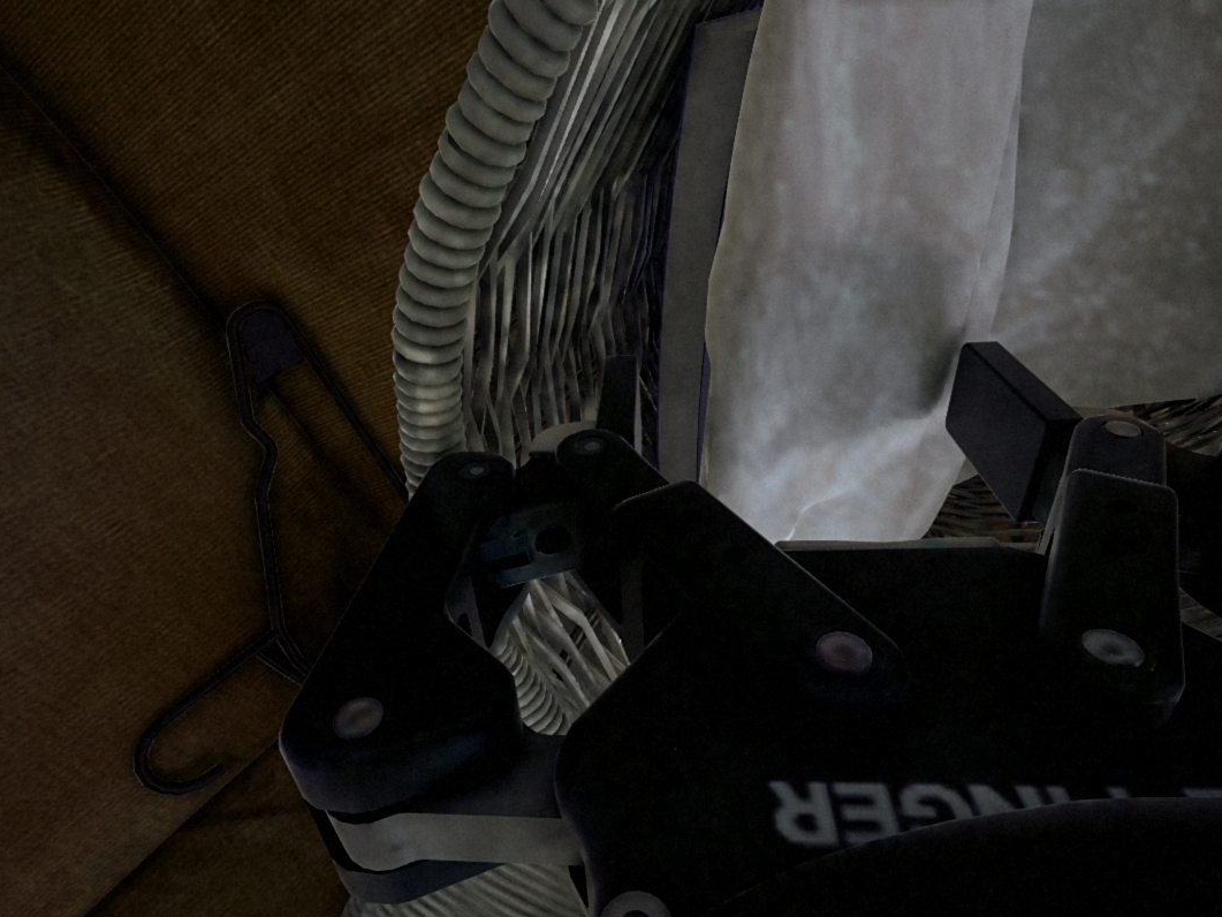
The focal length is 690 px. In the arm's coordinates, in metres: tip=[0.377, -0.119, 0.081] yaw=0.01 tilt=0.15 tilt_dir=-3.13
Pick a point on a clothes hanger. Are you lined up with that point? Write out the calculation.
Clothes hanger: pixel (271, 341)
Going straight down, the gripper lands at: (786, 336)
Gap right in the image ≈ -0.309 m
Gap up in the image ≈ -0.081 m
Image right, in the arm's axes = (cos(yaw), sin(yaw)) = (cos(0.01), sin(0.01)) = (1.000, 0.010)
Image up, in the arm's axes = (-sin(yaw), cos(yaw)) = (-0.010, 1.000)
Move = gap right × image right + gap up × image up = -0.309 × (1.000, 0.010) + (-0.081) × (-0.010, 1.000) = (-0.308, -0.084) m
Target = tip + move = (0.377, -0.119) + (-0.308, -0.084) = (0.069, -0.203) m
Length of the move = √((-0.308)² + (-0.084)²) = 0.319 m
Lined up (within 0.02 m)? 0.319 ≥ 0.02, so no
